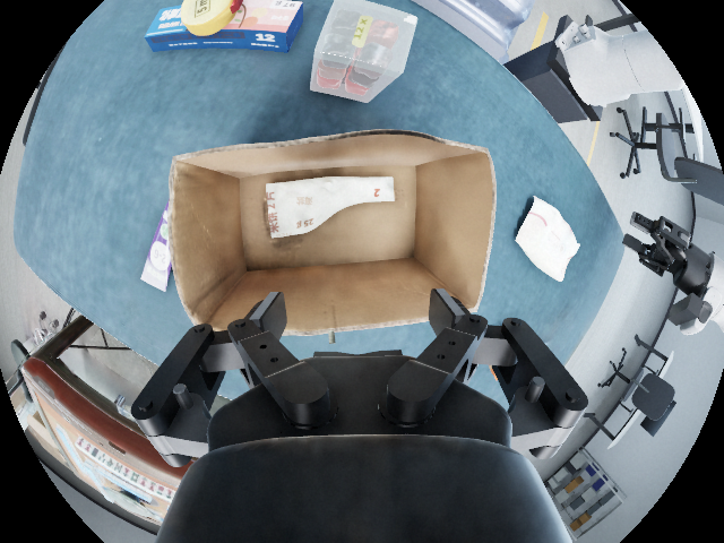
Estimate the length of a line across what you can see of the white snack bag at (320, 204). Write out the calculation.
Real size ≈ 15.0 cm
Edges: (268, 211), (393, 196)
Size in the image = √((393 - 268)² + (211 - 196)²) = 126 px
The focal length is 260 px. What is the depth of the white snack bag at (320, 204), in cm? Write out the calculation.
Distance from the camera = focal length × real size / size in the image = 260 × 15.0 / 126 = 31.0 cm
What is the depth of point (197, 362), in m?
0.078
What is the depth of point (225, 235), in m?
0.237
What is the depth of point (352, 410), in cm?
6.0
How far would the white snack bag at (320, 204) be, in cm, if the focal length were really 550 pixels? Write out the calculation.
Distance from the camera = focal length × real size / size in the image = 550 × 15.0 / 126 = 65.5 cm
